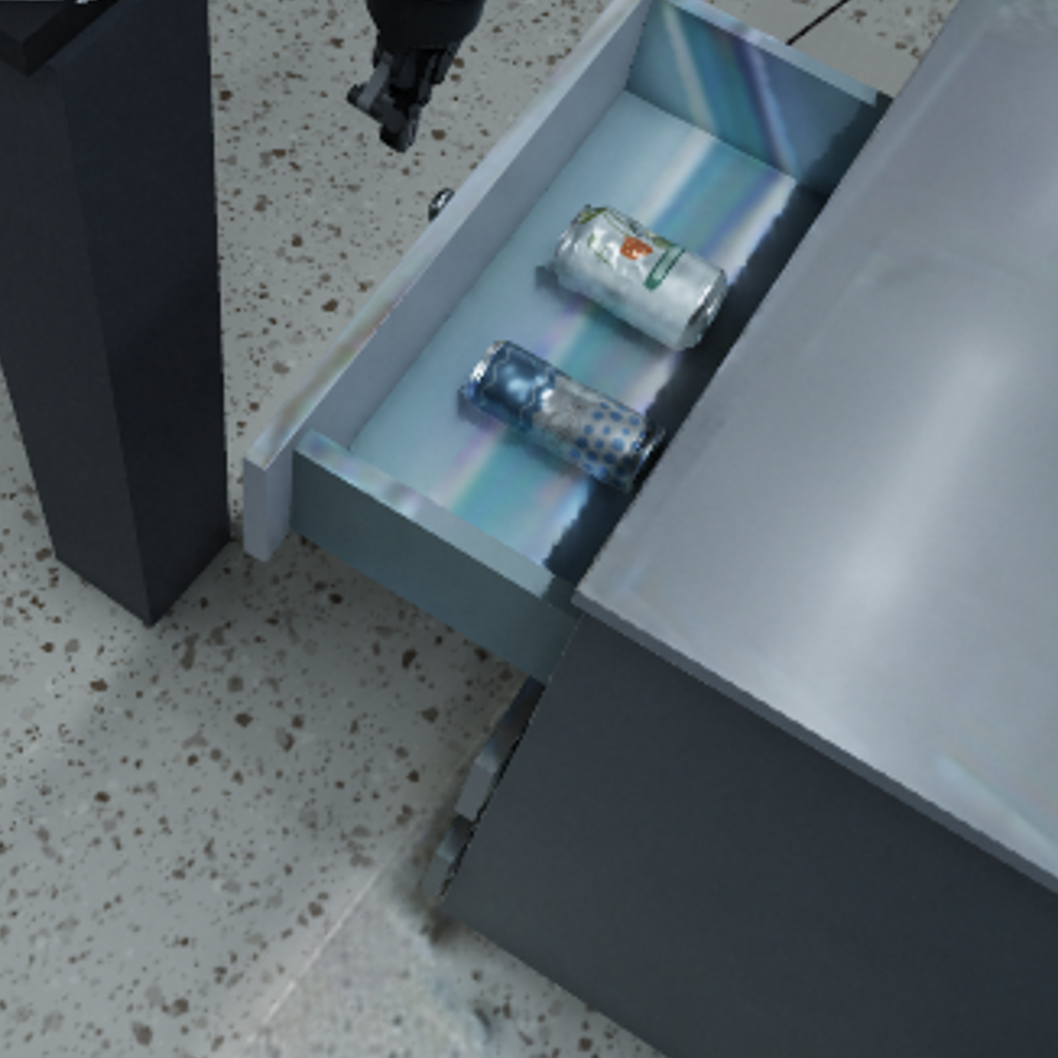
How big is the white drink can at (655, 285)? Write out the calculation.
True size: about 12.3 cm
Endpoints: (565, 233), (713, 318)
Size in pixels = sqrt((713 - 565)^2 + (318 - 233)^2) = 171 px
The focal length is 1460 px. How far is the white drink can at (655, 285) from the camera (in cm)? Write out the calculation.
Distance from the camera = focal length * true size / size in pixels = 1460 * 12.3 / 171 = 105.0 cm
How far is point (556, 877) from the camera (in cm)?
116.5
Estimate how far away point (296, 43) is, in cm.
203.0
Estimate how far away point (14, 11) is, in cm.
85.5
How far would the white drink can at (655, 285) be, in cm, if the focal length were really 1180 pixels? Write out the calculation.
Distance from the camera = focal length * true size / size in pixels = 1180 * 12.3 / 171 = 84.9 cm
